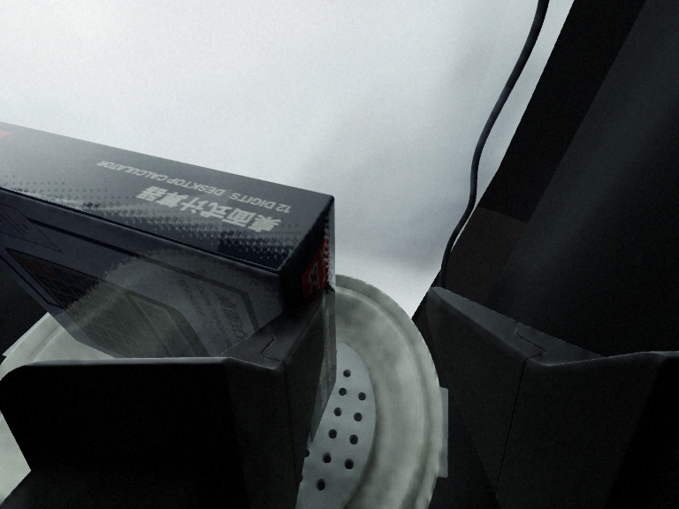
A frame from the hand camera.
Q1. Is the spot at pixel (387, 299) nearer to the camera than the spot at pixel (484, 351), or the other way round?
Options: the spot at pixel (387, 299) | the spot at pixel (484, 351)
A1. the spot at pixel (484, 351)

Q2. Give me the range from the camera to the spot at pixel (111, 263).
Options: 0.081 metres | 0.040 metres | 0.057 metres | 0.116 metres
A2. 0.116 metres

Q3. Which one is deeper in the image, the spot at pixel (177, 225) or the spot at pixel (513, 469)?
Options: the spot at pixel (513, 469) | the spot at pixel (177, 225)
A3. the spot at pixel (177, 225)

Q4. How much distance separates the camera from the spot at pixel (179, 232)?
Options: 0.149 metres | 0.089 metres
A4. 0.089 metres

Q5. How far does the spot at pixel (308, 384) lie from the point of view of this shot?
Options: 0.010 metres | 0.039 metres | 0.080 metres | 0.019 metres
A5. 0.080 metres

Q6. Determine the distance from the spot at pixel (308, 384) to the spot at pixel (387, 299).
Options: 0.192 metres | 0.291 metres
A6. 0.192 metres

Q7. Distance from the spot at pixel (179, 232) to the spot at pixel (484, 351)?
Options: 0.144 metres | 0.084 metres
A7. 0.084 metres

